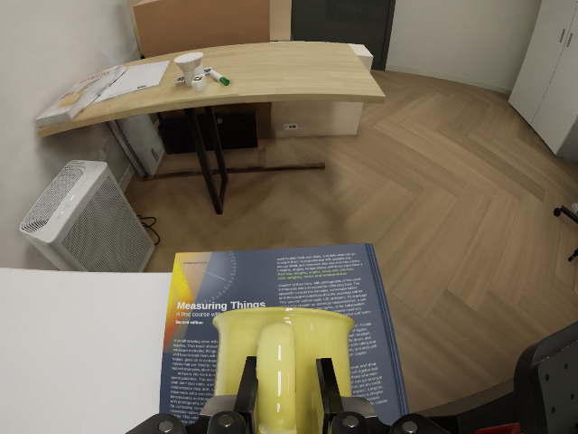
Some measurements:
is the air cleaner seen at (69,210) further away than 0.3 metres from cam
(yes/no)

yes

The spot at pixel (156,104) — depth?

0.71 metres

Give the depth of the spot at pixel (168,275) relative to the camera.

0.31 metres

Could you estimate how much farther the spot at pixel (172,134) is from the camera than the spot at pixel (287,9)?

0.27 metres

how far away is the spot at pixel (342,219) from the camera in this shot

1.28 metres

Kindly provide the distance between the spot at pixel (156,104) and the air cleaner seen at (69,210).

0.42 metres

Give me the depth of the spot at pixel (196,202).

1.35 metres

